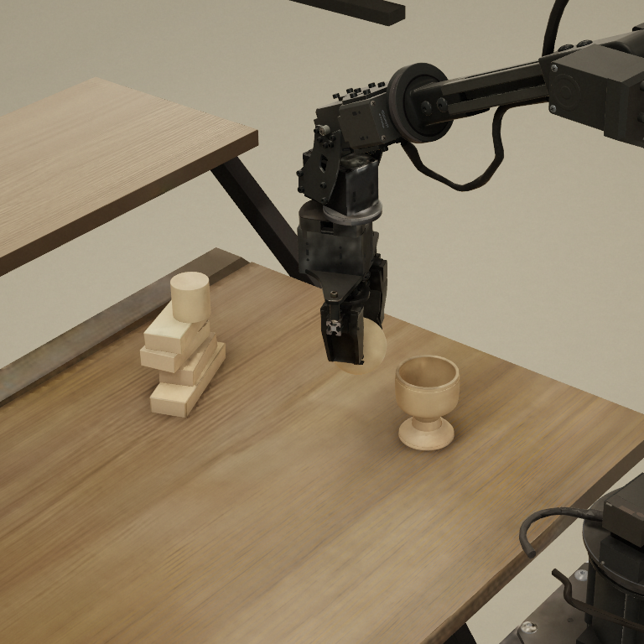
Prompt: Depth of the wooden cup located at column 434, row 390 from the viewer? Use centimetres. Return JSON.
Response: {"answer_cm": 112.6}

Prompt: Roughly how far is the wooden cup located at column 434, row 390 from the light wooden block located at column 147, row 359 in the actual scene? Use centimetres. Return JSON.
Response: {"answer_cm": 23.1}

Prompt: What's the depth of pixel column 355, row 371 in this frame? Use centimetres. Return JSON.
Response: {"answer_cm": 110.7}

Prompt: Work out how much farther the light wooden cylinder located at column 194, row 294 lies from the camera than pixel column 486, row 88 does. Use centimetres. Return JSON.
Response: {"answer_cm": 28.6}

Prompt: What depth would a depth sensor at the camera report for the light wooden block located at column 147, row 359? Use centimetres. Return JSON.
Response: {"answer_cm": 120.6}

Prompt: the depth at pixel column 524, row 389? Use centimetres. Return JSON.
Response: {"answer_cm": 122.4}

Prompt: Guess how far pixel column 360, row 637 is from the lens. Use centimetres. Return JSON.
Response: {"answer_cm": 98.6}

Prompt: Pixel column 182, row 418 is how far from the camera? Use centimetres. Return JSON.
Response: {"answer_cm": 119.9}

